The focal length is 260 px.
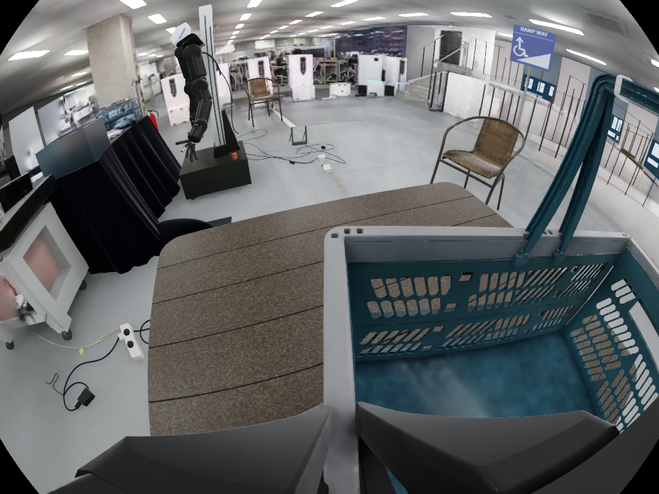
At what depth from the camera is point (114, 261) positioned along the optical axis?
123.3 centimetres

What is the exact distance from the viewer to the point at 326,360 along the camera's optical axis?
8.1 cm

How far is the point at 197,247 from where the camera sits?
463mm

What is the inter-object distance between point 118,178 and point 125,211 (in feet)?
0.72

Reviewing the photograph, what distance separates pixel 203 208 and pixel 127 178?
631 mm

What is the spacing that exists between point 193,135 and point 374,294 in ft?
5.20

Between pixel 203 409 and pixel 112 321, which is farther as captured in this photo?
pixel 112 321

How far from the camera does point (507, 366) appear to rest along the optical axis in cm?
20.4

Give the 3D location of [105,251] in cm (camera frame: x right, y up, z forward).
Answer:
(-136.1, -2.5, 119.2)

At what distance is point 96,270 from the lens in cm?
125.8

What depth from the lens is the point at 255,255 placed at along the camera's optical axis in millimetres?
447

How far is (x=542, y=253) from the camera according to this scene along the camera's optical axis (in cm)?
14.0

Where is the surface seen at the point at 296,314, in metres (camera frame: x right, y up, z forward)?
(-0.046, -0.094, 0.357)

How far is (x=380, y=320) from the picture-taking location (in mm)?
178

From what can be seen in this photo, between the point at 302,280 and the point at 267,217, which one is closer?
the point at 302,280

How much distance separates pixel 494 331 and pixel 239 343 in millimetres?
302

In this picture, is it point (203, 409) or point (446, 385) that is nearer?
point (446, 385)

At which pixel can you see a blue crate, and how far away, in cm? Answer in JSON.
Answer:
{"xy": [524, 379], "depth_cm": 19.0}
